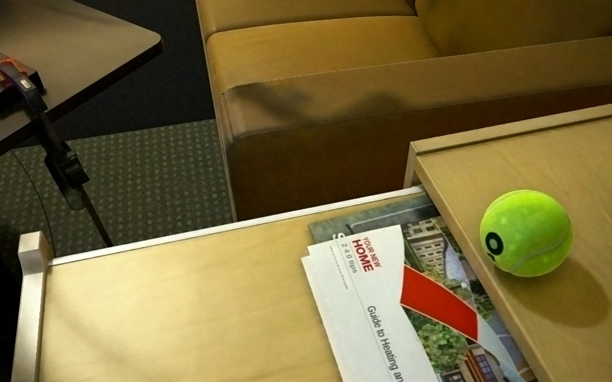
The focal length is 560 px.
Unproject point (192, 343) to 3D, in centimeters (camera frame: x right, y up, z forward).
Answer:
(-9.0, -12.2, 44.9)

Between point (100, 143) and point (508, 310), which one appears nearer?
point (508, 310)

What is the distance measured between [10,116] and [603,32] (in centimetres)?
77.3

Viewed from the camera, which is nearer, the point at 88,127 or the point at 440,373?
the point at 440,373

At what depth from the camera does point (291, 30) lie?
48.94 inches

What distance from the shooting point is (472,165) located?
0.536 m

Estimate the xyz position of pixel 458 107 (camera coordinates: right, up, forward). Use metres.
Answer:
(0.183, 0.100, 0.672)

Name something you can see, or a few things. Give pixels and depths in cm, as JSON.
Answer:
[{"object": "yellow green ball", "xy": [522, 246], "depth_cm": 40.3}]

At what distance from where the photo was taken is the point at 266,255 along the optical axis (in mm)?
511

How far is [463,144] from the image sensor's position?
55.3 centimetres

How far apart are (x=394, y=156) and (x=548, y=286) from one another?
11.93 inches

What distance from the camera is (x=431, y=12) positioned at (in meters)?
1.222

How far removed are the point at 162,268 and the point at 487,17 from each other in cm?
79.7

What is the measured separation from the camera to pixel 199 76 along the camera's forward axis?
6.370 ft

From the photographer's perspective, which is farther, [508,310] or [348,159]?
[348,159]

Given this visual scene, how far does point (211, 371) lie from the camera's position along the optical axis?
43.1 cm

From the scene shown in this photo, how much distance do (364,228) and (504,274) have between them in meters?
0.134

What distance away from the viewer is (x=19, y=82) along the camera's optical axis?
0.551 meters
